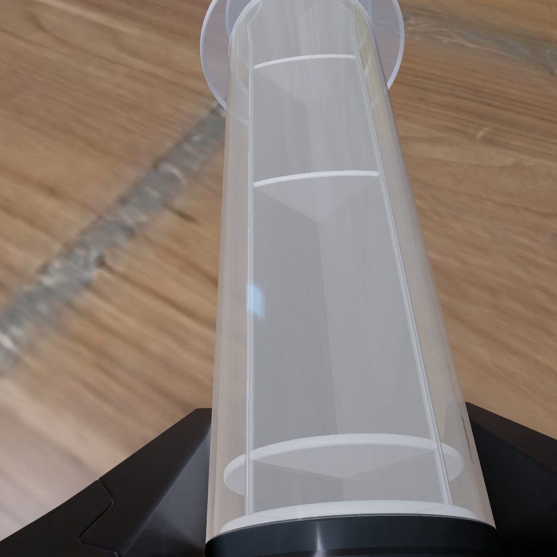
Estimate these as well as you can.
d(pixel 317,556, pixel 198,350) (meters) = 0.096
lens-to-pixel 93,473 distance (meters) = 0.135
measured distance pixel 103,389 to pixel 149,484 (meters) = 0.086
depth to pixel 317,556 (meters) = 0.064
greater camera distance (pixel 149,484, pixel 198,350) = pixel 198,350
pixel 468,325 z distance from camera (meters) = 0.159
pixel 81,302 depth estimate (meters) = 0.166
